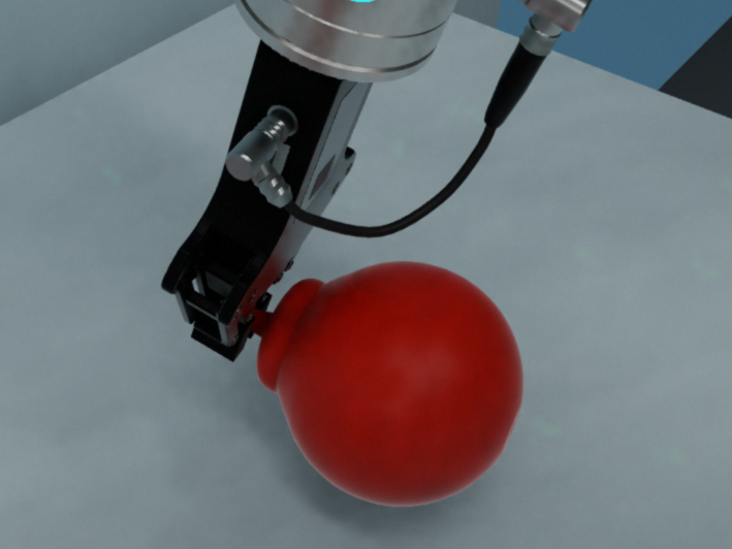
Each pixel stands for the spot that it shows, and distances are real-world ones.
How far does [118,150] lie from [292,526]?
10.46 inches

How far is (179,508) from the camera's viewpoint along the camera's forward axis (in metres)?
0.378

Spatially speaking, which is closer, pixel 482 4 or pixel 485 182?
pixel 485 182

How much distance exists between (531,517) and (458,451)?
0.098 meters

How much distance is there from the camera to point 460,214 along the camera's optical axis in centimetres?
52.1

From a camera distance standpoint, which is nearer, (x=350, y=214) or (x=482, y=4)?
(x=350, y=214)

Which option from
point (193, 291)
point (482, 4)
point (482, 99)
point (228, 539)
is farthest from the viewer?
point (482, 4)

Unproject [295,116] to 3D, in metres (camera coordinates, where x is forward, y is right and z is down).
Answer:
(0.255, -0.018, -0.042)

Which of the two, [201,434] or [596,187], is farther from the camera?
[596,187]

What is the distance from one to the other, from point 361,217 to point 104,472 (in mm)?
196

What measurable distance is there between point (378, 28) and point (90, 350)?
26.0 centimetres

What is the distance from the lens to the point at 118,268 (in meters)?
0.476

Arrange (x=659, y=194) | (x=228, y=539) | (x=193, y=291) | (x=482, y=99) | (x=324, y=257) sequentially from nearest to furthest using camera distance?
(x=193, y=291), (x=228, y=539), (x=324, y=257), (x=659, y=194), (x=482, y=99)

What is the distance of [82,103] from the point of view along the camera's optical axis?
580 mm

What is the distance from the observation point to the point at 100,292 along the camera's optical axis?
0.463 metres

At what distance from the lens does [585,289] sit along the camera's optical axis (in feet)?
1.583

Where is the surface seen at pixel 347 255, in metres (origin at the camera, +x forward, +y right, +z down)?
(0.492, -0.009, -0.010)

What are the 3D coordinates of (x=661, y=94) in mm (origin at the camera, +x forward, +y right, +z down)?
(623, 189, -116)

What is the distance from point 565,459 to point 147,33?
407 mm

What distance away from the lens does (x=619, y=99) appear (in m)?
0.615

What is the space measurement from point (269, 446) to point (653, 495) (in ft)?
0.517

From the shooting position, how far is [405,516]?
14.97 inches

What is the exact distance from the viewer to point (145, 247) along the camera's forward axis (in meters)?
0.489
